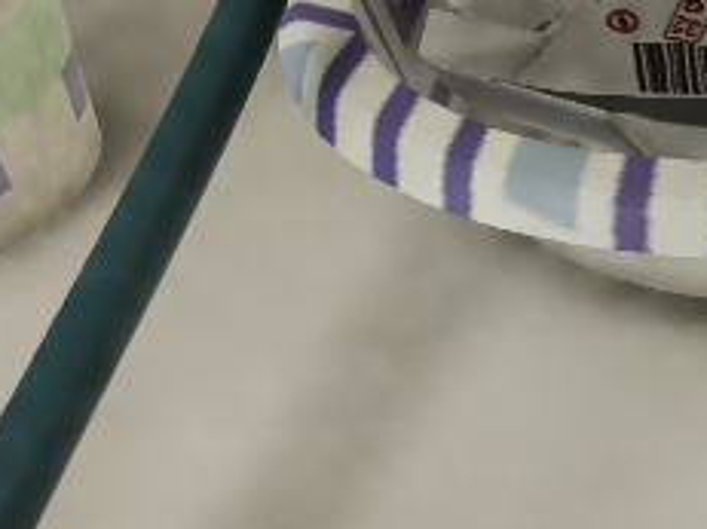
The camera is separated from the power cord at pixel (41, 451) by 11.3 centimetres.
Between the surface at (74, 466) and the surface at (105, 356), the nearer to the camera turns out to be the surface at (105, 356).
From the viewpoint of this photo, the surface at (466, 148) is 13.0 centimetres away.
The range from the camera to the surface at (439, 44) is 14.5 centimetres.
The surface at (26, 246) is more remote from the camera than the surface at (625, 435) by 6.3 centimetres.
The distance from the surface at (625, 435) to the power cord at pixel (41, 451) is 7.1 centimetres.
